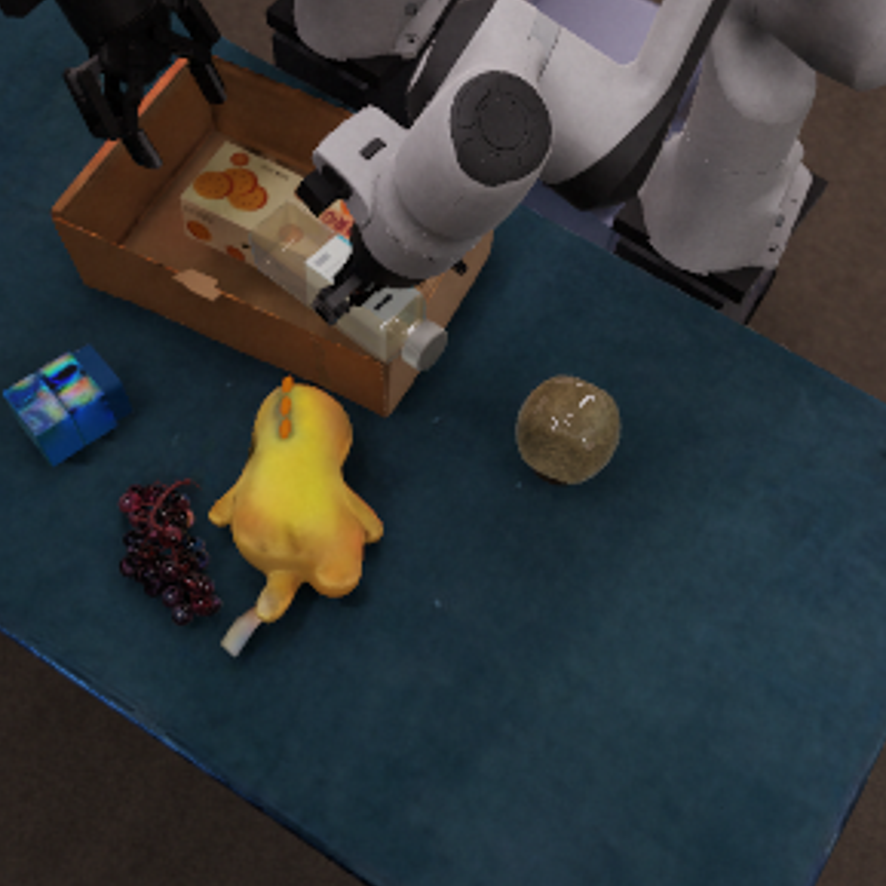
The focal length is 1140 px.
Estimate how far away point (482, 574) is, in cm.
109.5
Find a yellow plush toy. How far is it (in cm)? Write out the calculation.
Pixel: (286, 504)
Edges: (233, 653), (347, 417)
Size in pixels = √((347 − 233)² + (653 − 417)²) = 262 px
Physical size ≈ 24.6 cm
Distance from the camera = focal length × physical size ÷ size in pixels = 1140 × 24.6 ÷ 262 = 107.0 cm
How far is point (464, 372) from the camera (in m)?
1.19
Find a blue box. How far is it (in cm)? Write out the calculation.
Pixel: (56, 412)
Edges: (24, 431), (114, 374)
Size in pixels = √((114 − 24)² + (431 − 374)²) = 107 px
Physical size ≈ 9.8 cm
Distance from the camera = focal length × physical size ÷ size in pixels = 1140 × 9.8 ÷ 107 = 104.4 cm
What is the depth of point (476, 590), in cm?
108.8
